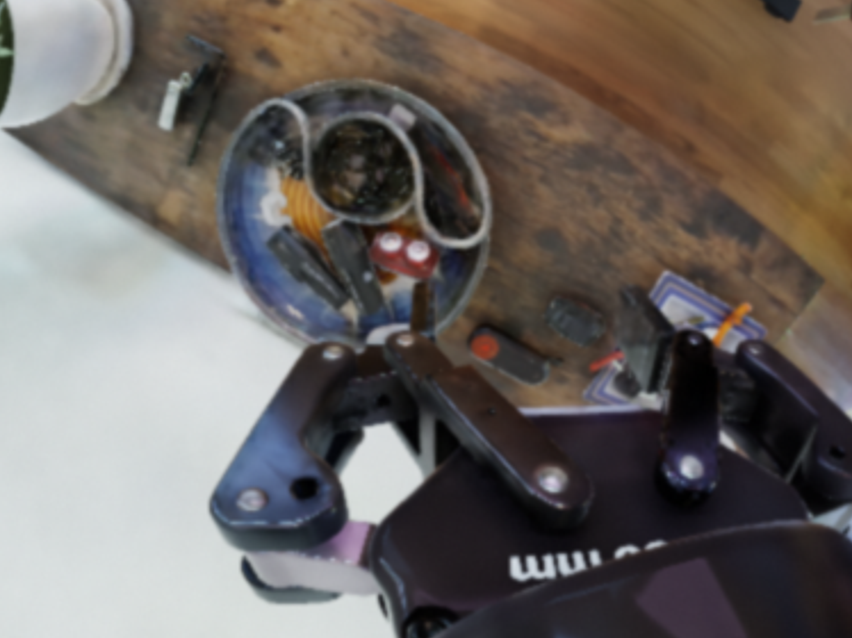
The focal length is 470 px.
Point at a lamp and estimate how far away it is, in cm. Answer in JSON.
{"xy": [297, 260], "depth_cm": 45.3}
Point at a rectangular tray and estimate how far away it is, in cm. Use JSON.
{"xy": [677, 290], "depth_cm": 40.8}
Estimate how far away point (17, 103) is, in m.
0.310
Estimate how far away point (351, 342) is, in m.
0.498
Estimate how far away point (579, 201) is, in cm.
41.6
